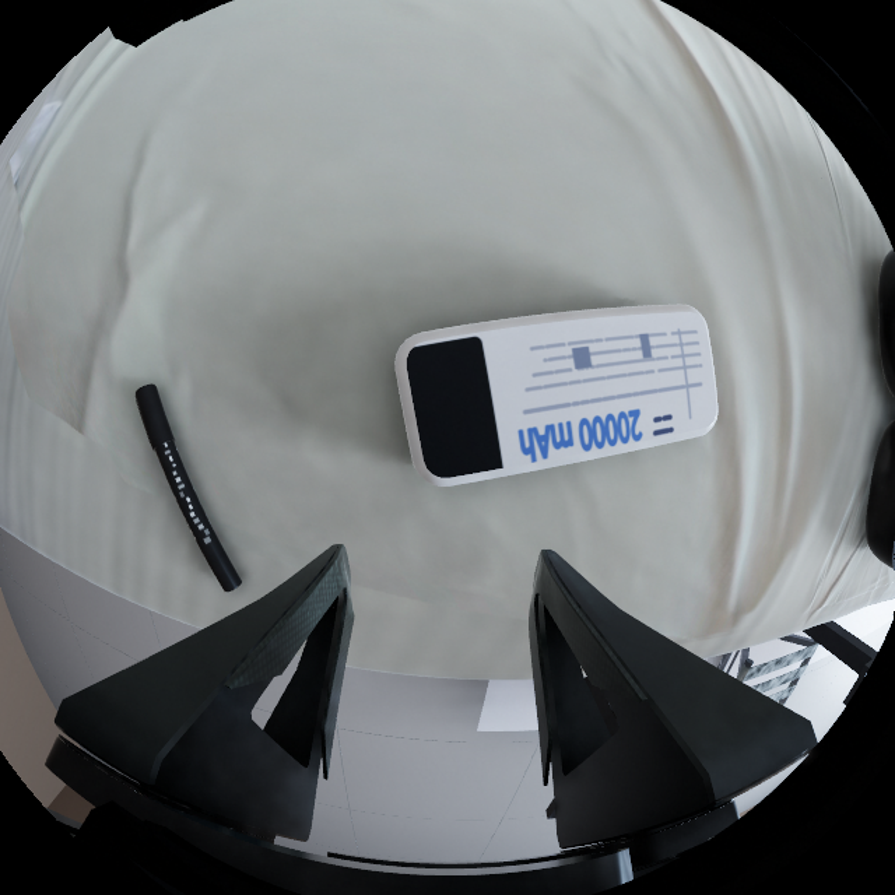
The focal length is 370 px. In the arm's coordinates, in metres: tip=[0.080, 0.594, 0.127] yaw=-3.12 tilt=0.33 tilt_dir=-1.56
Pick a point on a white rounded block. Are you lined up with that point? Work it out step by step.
White rounded block: at (466, 434)
Where the gripper would land: (442, 484)
Offset right in the picture ~ 0.010 m
Offset up in the picture ~ 0.031 m
Picture right, in the arm's axes = (cos(yaw), sin(yaw)) = (cos(-3.12), sin(-3.12)) = (-1.000, -0.022)
Picture up, in the arm's axes = (-sin(yaw), cos(yaw)) = (0.022, -1.000)
Move = offset right * picture right + offset up * picture up = 0.010 * (-1.000, -0.022) + 0.031 * (0.022, -1.000) = (-0.009, -0.031) m
New position = tip + move = (0.080, 0.594) + (-0.009, -0.031) = (0.071, 0.563) m
Length of the move = sqrt((-0.009)**2 + (-0.031)**2) = 0.032 m
Lined up (within 0.02 m)? 0.032 >= 0.02, so no
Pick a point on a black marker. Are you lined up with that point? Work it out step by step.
Black marker: at (216, 560)
Where the gripper would land: (442, 484)
Offset right in the picture ~ -0.137 m
Offset up in the picture ~ -0.051 m
Picture right, in the arm's axes = (cos(yaw), sin(yaw)) = (cos(-3.12), sin(-3.12)) = (-1.000, -0.022)
Picture up, in the arm's axes = (-sin(yaw), cos(yaw)) = (0.022, -1.000)
Move = offset right * picture right + offset up * picture up = -0.137 * (-1.000, -0.022) + (-0.051) * (0.022, -1.000) = (0.136, 0.054) m
New position = tip + move = (0.080, 0.594) + (0.136, 0.054) = (0.216, 0.648) m
Length of the move = sqrt(0.136**2 + 0.054**2) = 0.146 m
Lined up (within 0.02 m)? 0.146 >= 0.02, so no
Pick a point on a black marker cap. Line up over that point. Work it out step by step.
Black marker cap: at (157, 424)
Where the gripper would land: (442, 484)
Offset right in the picture ~ -0.172 m
Offset up in the picture ~ 0.032 m
Picture right, in the arm's axes = (cos(yaw), sin(yaw)) = (cos(-3.12), sin(-3.12)) = (-1.000, -0.022)
Picture up, in the arm's axes = (-sin(yaw), cos(yaw)) = (0.022, -1.000)
Move = offset right * picture right + offset up * picture up = -0.172 * (-1.000, -0.022) + 0.032 * (0.022, -1.000) = (0.173, -0.028) m
New position = tip + move = (0.080, 0.594) + (0.173, -0.028) = (0.253, 0.566) m
Length of the move = sqrt(0.173**2 + (-0.028)**2) = 0.175 m
Lined up before moving (within 0.02 m)? 0.175 >= 0.02, so no
